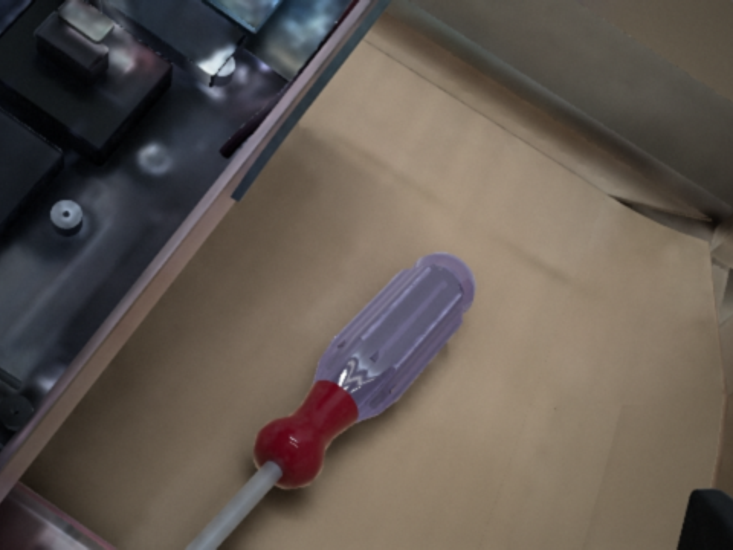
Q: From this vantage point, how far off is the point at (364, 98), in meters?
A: It's roughly 0.377 m from the lens.
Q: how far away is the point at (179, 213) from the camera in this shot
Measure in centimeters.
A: Maybe 21.9 cm.
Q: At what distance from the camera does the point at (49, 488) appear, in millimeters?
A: Maybe 260 mm.
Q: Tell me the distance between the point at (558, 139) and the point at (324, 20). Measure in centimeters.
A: It comes to 17.8 cm.
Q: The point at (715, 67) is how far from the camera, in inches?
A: It's roughly 13.8 in from the lens.
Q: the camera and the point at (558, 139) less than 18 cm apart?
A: nope
